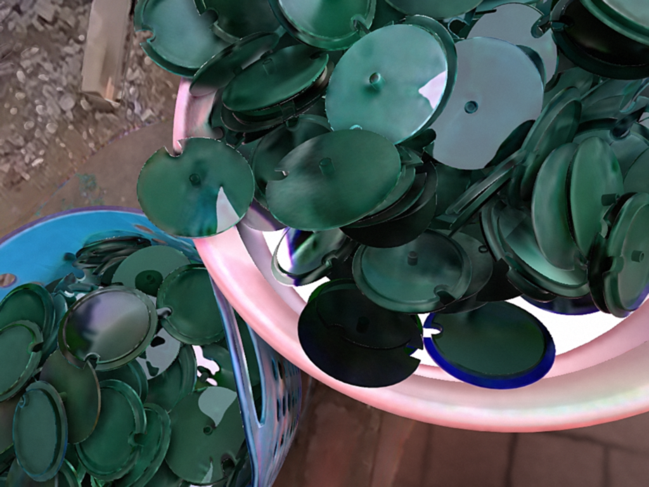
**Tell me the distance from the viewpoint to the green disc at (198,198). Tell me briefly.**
From where the picture was taken, the green disc at (198,198) is about 279 millimeters away.

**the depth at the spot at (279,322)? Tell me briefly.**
In camera coordinates, the spot at (279,322) has a depth of 266 millimeters.

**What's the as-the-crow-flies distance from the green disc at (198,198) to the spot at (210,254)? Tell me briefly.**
The straight-line distance between the green disc at (198,198) and the spot at (210,254) is 39 millimeters.

